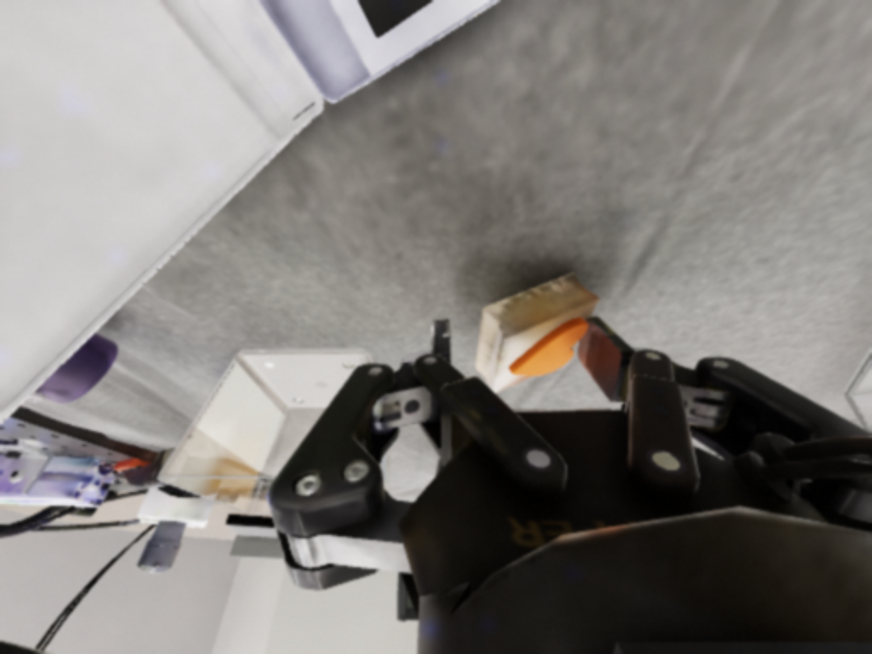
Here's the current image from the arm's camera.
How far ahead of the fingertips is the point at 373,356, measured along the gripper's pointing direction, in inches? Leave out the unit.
1.5
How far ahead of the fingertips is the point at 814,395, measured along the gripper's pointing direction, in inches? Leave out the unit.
2.4
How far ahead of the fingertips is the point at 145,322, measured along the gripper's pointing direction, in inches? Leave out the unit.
0.9
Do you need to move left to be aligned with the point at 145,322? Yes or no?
Yes.
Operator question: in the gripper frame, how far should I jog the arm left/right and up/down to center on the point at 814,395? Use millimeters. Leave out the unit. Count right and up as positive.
[+235, -74]
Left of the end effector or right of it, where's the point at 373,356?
left
